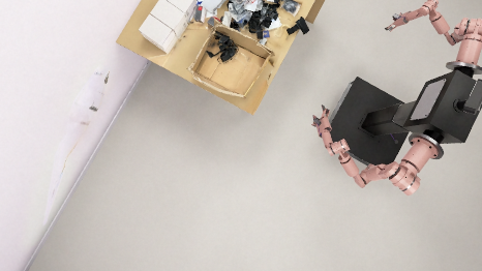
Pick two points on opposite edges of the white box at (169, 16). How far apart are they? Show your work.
Actual span ≈ 20.5 cm
Endpoints: (155, 5), (181, 25)
Span in pixels = √((181 − 155)² + (25 − 5)²) = 33 px
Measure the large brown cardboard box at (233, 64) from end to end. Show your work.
Actual span ≈ 42.0 cm
Endpoints: (201, 46), (257, 77)
Span in pixels = √((257 − 201)² + (77 − 46)²) = 64 px
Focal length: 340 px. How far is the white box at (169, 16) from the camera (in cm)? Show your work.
Distance = focal length × actual span ÷ span in pixels = 340 × 20.5 ÷ 33 = 211.2 cm
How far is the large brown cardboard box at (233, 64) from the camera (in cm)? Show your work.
Distance = focal length × actual span ÷ span in pixels = 340 × 42.0 ÷ 64 = 223.1 cm
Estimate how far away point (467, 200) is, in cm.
293.6
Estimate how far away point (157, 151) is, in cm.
294.3
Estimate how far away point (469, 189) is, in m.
2.948
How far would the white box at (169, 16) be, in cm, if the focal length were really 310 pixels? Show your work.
Distance = focal length × actual span ÷ span in pixels = 310 × 20.5 ÷ 33 = 192.6 cm
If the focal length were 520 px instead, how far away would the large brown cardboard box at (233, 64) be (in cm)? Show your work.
Distance = focal length × actual span ÷ span in pixels = 520 × 42.0 ÷ 64 = 341.2 cm
